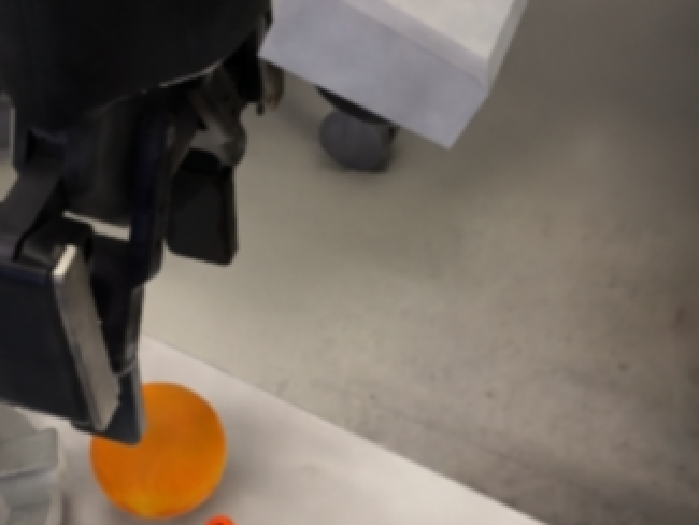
checking depth order, the spot at pixel 190,384 or the spot at pixel 155,164 nearer the camera?
The spot at pixel 155,164.
checking depth order, the spot at pixel 153,52 or the spot at pixel 317,455 nearer the camera?
The spot at pixel 153,52.
checking depth order, the spot at pixel 265,401 or the spot at pixel 358,136 nearer the camera?
The spot at pixel 265,401.
Find the depth of the spot at pixel 188,414.
0.412 metres.
How far do you reckon the spot at pixel 358,136 is from the spot at pixel 188,414?
0.899 metres.
